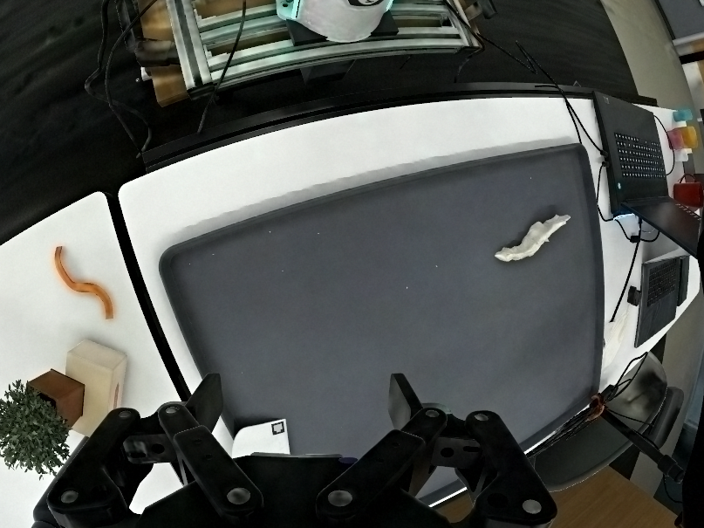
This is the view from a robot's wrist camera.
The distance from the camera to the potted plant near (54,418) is two hundred thirty-two millimetres.
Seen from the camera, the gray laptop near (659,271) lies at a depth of seven hundred twenty-four millimetres.
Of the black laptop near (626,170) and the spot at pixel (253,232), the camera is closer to the spot at pixel (253,232).
